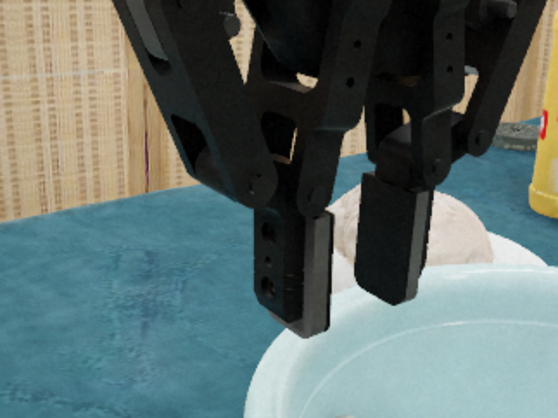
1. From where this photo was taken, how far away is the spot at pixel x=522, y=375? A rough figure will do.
16 inches
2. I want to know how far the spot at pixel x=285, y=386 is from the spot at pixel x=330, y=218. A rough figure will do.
5 inches
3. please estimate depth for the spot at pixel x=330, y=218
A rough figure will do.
8 inches
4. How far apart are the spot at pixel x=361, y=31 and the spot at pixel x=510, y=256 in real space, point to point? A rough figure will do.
18 inches
